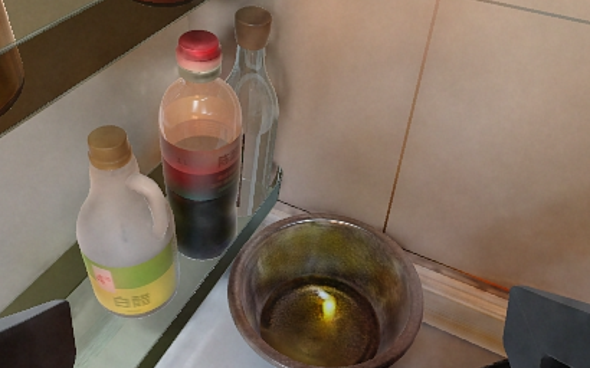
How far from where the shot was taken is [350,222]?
0.602m

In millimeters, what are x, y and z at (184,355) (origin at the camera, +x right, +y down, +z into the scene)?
(-123, 191, 577)

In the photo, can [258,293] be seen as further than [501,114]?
Yes

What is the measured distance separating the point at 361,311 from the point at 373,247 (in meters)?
0.077

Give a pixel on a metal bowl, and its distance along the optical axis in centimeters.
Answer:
(289, 311), 60.4 centimeters

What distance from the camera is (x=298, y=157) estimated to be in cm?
58.5

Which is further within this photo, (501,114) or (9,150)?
(501,114)

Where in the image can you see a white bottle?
[117,222]

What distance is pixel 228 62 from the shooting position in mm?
542

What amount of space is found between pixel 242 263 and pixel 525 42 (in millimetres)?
343

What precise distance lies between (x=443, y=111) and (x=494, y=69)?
0.060m

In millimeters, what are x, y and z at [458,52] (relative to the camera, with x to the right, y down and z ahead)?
(135, -110, 424)

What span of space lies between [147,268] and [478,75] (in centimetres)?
32.6

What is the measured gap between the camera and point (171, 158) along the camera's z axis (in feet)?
1.445

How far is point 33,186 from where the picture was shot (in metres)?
0.422

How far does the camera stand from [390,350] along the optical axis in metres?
0.489

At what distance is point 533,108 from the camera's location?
1.400 feet

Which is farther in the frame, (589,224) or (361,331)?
(361,331)

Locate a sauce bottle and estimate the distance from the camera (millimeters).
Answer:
(194,117), 407 millimeters

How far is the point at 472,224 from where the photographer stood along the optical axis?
1.749ft
